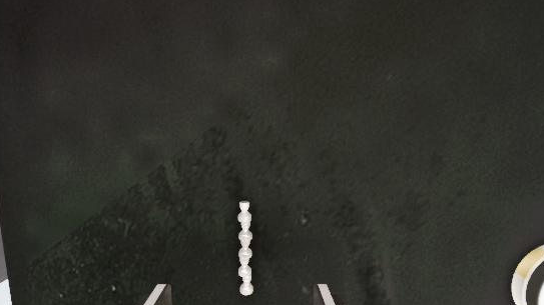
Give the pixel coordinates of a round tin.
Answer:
(522, 278)

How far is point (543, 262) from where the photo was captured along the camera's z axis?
0.723 ft

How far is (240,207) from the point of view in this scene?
211 mm

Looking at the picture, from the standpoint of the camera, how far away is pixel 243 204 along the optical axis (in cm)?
21.0

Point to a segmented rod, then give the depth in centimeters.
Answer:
(245, 233), 21.1 centimeters

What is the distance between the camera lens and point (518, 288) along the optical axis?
0.228 m

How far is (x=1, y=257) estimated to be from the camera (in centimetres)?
33.0
